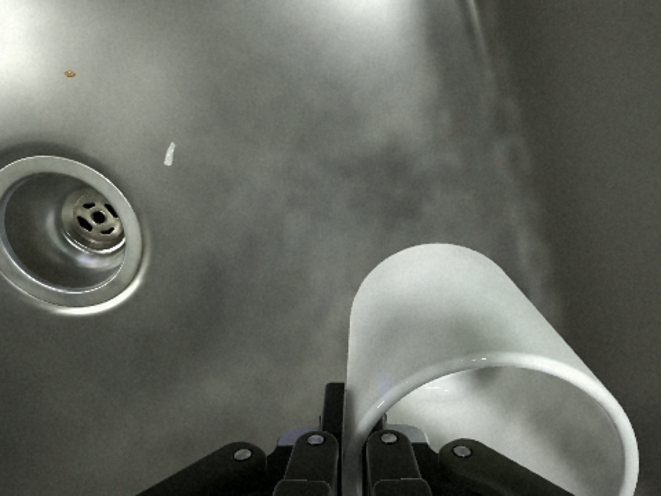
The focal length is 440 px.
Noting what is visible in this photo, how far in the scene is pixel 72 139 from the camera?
0.302m

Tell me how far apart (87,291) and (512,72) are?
12.95 inches

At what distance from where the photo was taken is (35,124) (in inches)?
11.77

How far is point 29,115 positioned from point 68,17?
6.7cm

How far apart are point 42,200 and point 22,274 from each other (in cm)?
5.8

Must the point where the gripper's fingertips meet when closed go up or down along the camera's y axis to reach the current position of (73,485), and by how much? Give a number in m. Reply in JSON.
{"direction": "down", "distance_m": 0.143}

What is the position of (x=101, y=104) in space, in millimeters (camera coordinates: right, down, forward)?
(-146, -92, 293)

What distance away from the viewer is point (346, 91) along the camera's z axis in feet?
0.922

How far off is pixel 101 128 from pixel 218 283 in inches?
5.02

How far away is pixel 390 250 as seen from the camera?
31.5 centimetres

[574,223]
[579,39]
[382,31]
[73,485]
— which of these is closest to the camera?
[579,39]

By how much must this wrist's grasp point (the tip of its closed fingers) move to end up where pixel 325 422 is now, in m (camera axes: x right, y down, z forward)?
(-0.010, -0.006, -0.030)

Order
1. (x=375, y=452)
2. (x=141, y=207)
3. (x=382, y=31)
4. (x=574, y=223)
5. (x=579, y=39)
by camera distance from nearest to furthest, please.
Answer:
(x=375, y=452)
(x=579, y=39)
(x=574, y=223)
(x=382, y=31)
(x=141, y=207)

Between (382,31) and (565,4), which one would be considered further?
(382,31)

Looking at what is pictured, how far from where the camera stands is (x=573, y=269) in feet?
0.857

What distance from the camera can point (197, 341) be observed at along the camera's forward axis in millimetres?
347

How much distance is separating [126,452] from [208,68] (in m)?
0.313

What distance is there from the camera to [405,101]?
11.05 inches

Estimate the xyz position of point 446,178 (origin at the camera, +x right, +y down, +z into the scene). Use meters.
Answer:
(0.079, -0.047, 0.295)

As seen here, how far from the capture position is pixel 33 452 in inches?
15.04

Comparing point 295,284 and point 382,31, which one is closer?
point 382,31

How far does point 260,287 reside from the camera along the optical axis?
33.1cm

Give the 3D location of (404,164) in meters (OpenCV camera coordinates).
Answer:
(0.050, -0.056, 0.294)

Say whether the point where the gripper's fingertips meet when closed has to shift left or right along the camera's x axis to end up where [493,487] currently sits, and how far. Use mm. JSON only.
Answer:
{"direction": "right", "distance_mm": 28}

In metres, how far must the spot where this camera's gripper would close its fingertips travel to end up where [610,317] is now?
0.157

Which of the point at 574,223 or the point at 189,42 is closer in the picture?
the point at 574,223

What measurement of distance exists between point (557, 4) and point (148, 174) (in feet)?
0.844
